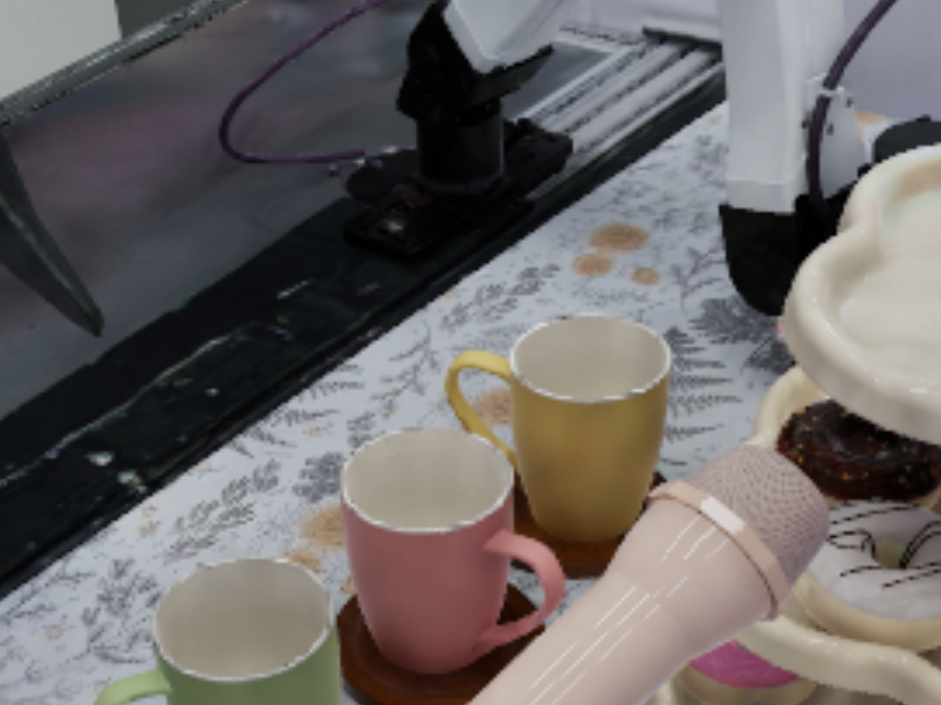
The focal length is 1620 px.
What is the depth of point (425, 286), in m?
1.13
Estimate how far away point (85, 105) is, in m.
1.42
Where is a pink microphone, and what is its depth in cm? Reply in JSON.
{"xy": [727, 550], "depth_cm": 45.4}
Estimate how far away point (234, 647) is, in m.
0.77
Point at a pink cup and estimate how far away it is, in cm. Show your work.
Position in the image: (407, 592)
Opposite edges: (382, 434), (490, 648)
Apparent span = √((490 - 382)² + (648 - 434)²) = 240 px
Physical span ≈ 11.8 cm
Depth = focal length · physical span / apparent span = 1620 · 11.8 / 240 = 79.7 cm
